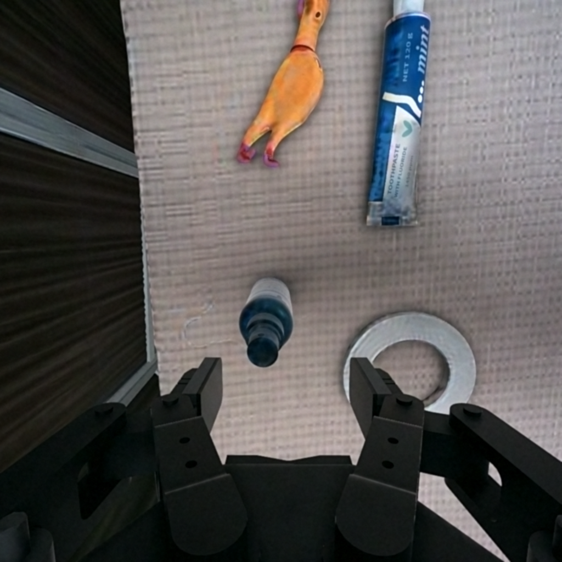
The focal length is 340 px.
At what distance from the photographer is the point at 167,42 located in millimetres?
304

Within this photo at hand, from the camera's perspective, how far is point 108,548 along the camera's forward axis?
59 mm

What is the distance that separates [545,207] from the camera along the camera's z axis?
0.324m

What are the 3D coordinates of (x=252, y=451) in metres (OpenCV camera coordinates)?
(-0.031, 0.186, 0.365)

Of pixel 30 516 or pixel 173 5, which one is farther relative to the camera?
pixel 173 5

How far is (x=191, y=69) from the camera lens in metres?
0.307

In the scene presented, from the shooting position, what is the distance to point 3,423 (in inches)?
18.55

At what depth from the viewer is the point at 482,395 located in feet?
1.162

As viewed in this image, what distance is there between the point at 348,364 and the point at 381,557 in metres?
0.296

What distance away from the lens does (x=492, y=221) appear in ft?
1.071

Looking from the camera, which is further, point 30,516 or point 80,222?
point 80,222

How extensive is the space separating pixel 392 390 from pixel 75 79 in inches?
30.68

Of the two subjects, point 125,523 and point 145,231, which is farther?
point 125,523

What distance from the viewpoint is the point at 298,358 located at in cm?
34.9

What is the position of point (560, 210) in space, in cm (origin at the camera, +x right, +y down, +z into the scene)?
(27.0, -6.8, 32.5)

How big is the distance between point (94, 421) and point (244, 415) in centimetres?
28.3

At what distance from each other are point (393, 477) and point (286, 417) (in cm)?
31.1
